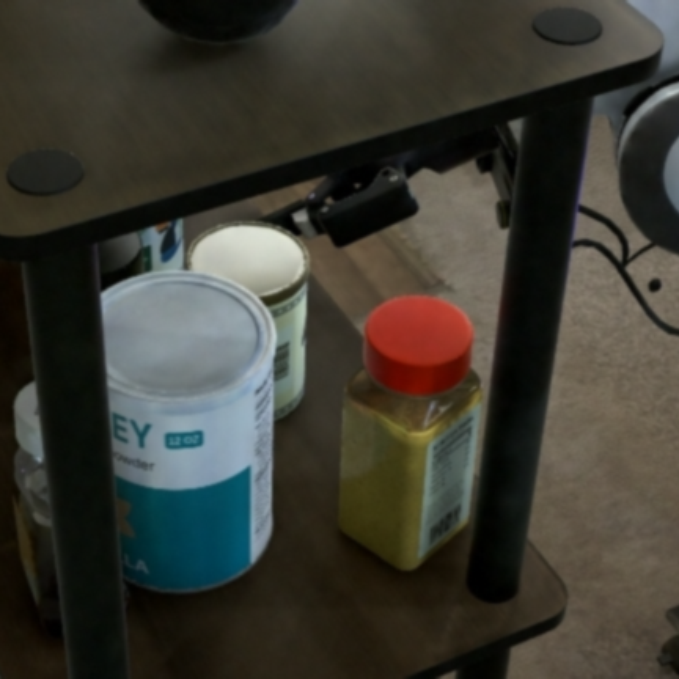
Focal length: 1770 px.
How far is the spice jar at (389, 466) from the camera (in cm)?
97.2
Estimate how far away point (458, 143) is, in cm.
111.7
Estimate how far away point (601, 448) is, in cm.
251.4
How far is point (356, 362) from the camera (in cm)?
109.4
